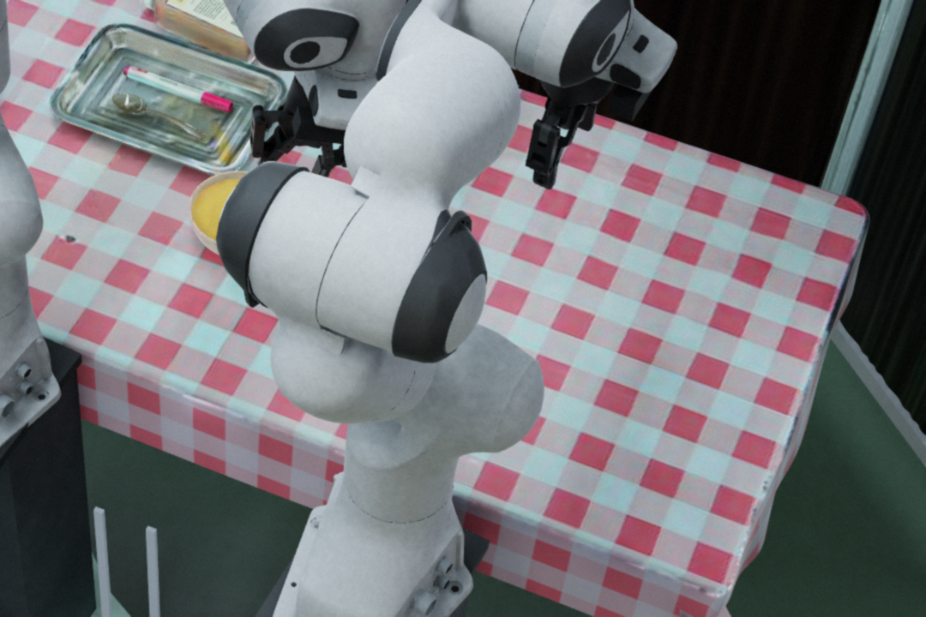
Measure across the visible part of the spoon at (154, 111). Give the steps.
Physical span ≈ 11.3 cm
Opposite edges: (112, 96), (195, 127)
Apparent span = sqrt((195 - 112)^2 + (127 - 96)^2) = 89 px
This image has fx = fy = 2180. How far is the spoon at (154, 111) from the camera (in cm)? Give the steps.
Distance = focal length * physical span / apparent span = 2180 * 11.3 / 89 = 276.8 cm
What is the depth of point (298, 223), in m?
1.662
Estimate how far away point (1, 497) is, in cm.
244.5
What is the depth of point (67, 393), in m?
2.457
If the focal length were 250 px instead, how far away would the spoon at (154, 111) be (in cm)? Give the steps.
Distance = focal length * physical span / apparent span = 250 * 11.3 / 89 = 31.7 cm
